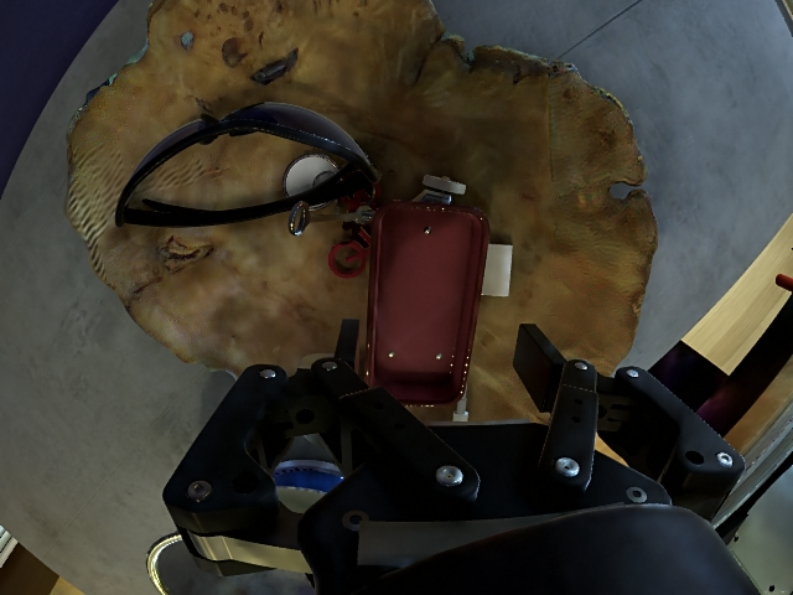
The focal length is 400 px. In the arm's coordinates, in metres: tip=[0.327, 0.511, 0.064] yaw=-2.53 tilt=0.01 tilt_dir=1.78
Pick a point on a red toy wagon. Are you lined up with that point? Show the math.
Red toy wagon: at (403, 326)
Where the gripper would land: (431, 315)
Offset right in the picture ≈ -0.013 m
Offset up in the picture ≈ -0.007 m
Picture right, in the arm's axes = (cos(yaw), sin(yaw)) = (cos(-2.53), sin(-2.53)) = (-0.819, -0.574)
Picture up, in the arm's axes = (-sin(yaw), cos(yaw)) = (0.574, -0.819)
Move = offset right * picture right + offset up * picture up = -0.013 * (-0.819, -0.574) + (-0.007) * (0.574, -0.819) = (0.007, 0.013) m
Target = tip + move = (0.327, 0.511) + (0.007, 0.013) = (0.334, 0.524) m
Distance to move = sqrt(0.007^2 + 0.013^2) = 0.015 m
Lined up (within 0.02 m)? 0.015 < 0.02, so yes
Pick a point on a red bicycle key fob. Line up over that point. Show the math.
Red bicycle key fob: at (363, 253)
Where the gripper would land: (431, 315)
Offset right in the picture ≈ -0.034 m
Offset up in the picture ≈ 0.024 m
Picture right, in the arm's axes = (cos(yaw), sin(yaw)) = (cos(-2.53), sin(-2.53)) = (-0.819, -0.574)
Picture up, in the arm's axes = (-sin(yaw), cos(yaw)) = (0.574, -0.819)
Move = offset right * picture right + offset up * picture up = -0.034 * (-0.819, -0.574) + 0.024 * (0.574, -0.819) = (0.042, 0.000) m
Target = tip + move = (0.327, 0.511) + (0.042, 0.000) = (0.369, 0.511) m
Distance to move = sqrt(0.042^2 + 0.000^2) = 0.042 m
Lined up already (within 0.02 m)? 0.042 >= 0.02, so no
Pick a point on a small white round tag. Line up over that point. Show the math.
Small white round tag: at (304, 172)
Where the gripper would land: (431, 315)
Offset right in the picture ≈ -0.066 m
Offset up in the picture ≈ 0.066 m
Picture right, in the arm's axes = (cos(yaw), sin(yaw)) = (cos(-2.53), sin(-2.53)) = (-0.819, -0.574)
Picture up, in the arm's axes = (-sin(yaw), cos(yaw)) = (0.574, -0.819)
Move = offset right * picture right + offset up * picture up = -0.066 * (-0.819, -0.574) + 0.066 * (0.574, -0.819) = (0.092, -0.016) m
Target = tip + move = (0.327, 0.511) + (0.092, -0.016) = (0.419, 0.495) m
Distance to move = sqrt(0.092^2 + (-0.016)^2) = 0.093 m
Lined up already (within 0.02 m)? 0.093 >= 0.02, so no
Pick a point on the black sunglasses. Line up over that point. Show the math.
Black sunglasses: at (336, 138)
Where the gripper would land: (431, 315)
Offset right in the picture ≈ -0.047 m
Offset up in the picture ≈ 0.082 m
Picture right, in the arm's axes = (cos(yaw), sin(yaw)) = (cos(-2.53), sin(-2.53)) = (-0.819, -0.574)
Picture up, in the arm's axes = (-sin(yaw), cos(yaw)) = (0.574, -0.819)
Move = offset right * picture right + offset up * picture up = -0.047 * (-0.819, -0.574) + 0.082 * (0.574, -0.819) = (0.086, -0.040) m
Target = tip + move = (0.327, 0.511) + (0.086, -0.040) = (0.413, 0.471) m
Distance to move = sqrt(0.086^2 + (-0.040)^2) = 0.095 m
Lined up already (within 0.02 m)? 0.095 >= 0.02, so no
